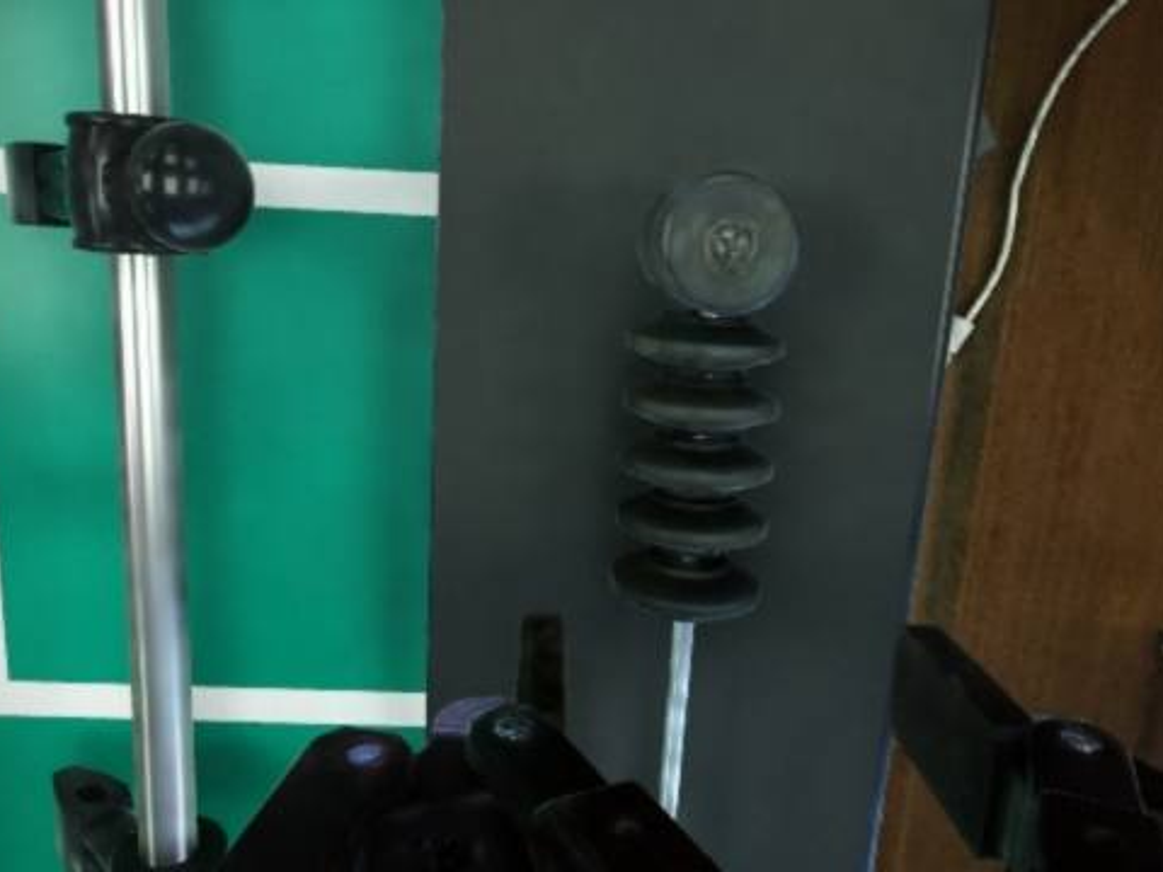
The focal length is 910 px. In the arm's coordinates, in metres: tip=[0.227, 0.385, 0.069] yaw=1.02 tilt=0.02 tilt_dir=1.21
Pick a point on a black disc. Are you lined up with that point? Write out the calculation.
Black disc: pixel (684, 599)
Going straight down, the gripper lands at: (703, 619)
Gap right in the picture ≈ -0.005 m
Gap up in the picture ≈ 0.006 m
Picture right, in the arm's axes = (cos(yaw), sin(yaw)) = (cos(1.02), sin(1.02)) = (0.523, 0.852)
Picture up, in the arm's axes = (-sin(yaw), cos(yaw)) = (-0.852, 0.523)
Move = gap right · picture right + gap up · picture up = -0.005 · (0.523, 0.852) + 0.006 · (-0.852, 0.523) = (-0.008, -0.001) m
Target = tip + move = (0.227, 0.385) + (-0.008, -0.001) = (0.219, 0.384) m
Distance to move = √((-0.008)² + (-0.001)²) = 0.008 m
Lined up (within 0.02 m)? 0.008 < 0.02, so yes
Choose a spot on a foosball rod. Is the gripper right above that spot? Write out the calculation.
Foosball rod: pixel (187, 185)
Going straight down, the gripper lands at: (703, 619)
Gap right in the picture ≈ -0.114 m
Gap up in the picture ≈ 0.084 m
Picture right, in the arm's axes = (cos(yaw), sin(yaw)) = (cos(1.02), sin(1.02)) = (0.523, 0.852)
Picture up, in the arm's axes = (-sin(yaw), cos(yaw)) = (-0.852, 0.523)
Move = gap right · picture right + gap up · picture up = -0.114 · (0.523, 0.852) + 0.084 · (-0.852, 0.523) = (-0.131, -0.053) m
Target = tip + move = (0.227, 0.385) + (-0.131, -0.053) = (0.096, 0.332) m
Distance to move = √((-0.131)² + (-0.053)²) = 0.141 m
Lined up (within 0.02 m)? 0.141 ≥ 0.02, so no
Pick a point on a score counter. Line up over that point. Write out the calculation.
Score counter: pixel (691, 241)
Going straight down, the gripper lands at: (703, 619)
Gap right in the picture ≈ -0.008 m
Gap up in the picture ≈ 0.076 m
Picture right, in the arm's axes = (cos(yaw), sin(yaw)) = (cos(1.02), sin(1.02)) = (0.523, 0.852)
Picture up, in the arm's axes = (-sin(yaw), cos(yaw)) = (-0.852, 0.523)
Move = gap right · picture right + gap up · picture up = -0.008 · (0.523, 0.852) + 0.076 · (-0.852, 0.523) = (-0.069, 0.033) m
Target = tip + move = (0.227, 0.385) + (-0.069, 0.033) = (0.158, 0.418) m
Distance to move = √((-0.069)² + 0.033²) = 0.076 m
Lined up before the move (within 0.02 m)? 0.076 ≥ 0.02, so no
